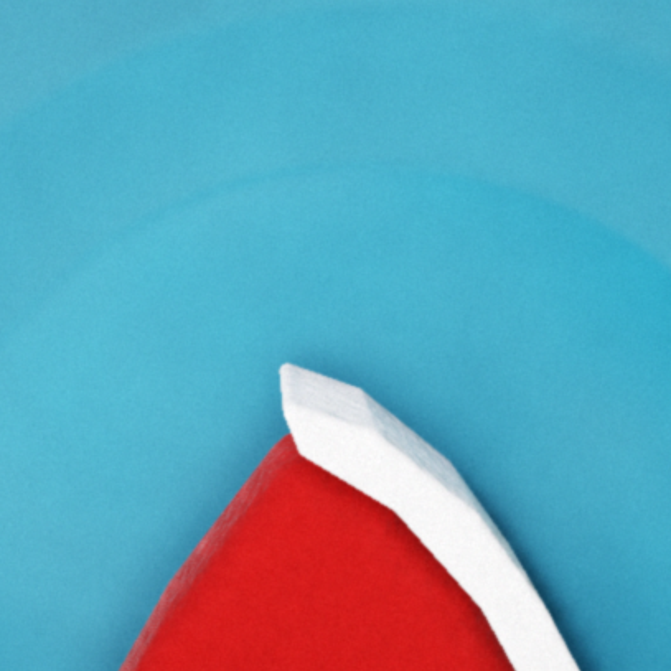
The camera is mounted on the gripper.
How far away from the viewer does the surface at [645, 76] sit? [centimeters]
14.4 cm.
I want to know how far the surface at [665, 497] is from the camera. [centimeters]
16.4 cm.
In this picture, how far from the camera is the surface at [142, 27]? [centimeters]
13.9 cm.
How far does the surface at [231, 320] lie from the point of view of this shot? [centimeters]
15.5 cm.
